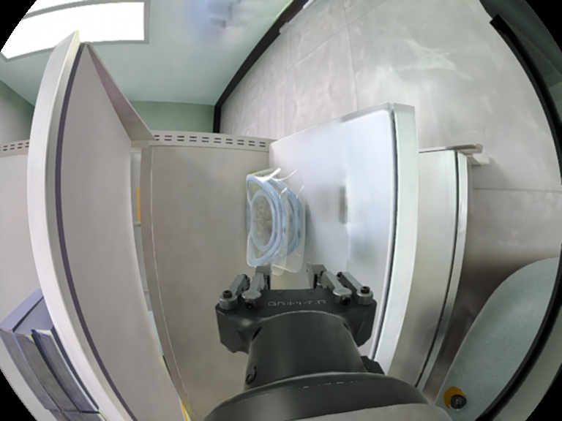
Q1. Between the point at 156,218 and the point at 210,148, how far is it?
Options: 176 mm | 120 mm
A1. 176 mm

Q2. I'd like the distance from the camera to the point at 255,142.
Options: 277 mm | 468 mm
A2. 468 mm

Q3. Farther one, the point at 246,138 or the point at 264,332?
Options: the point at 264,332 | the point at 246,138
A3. the point at 246,138

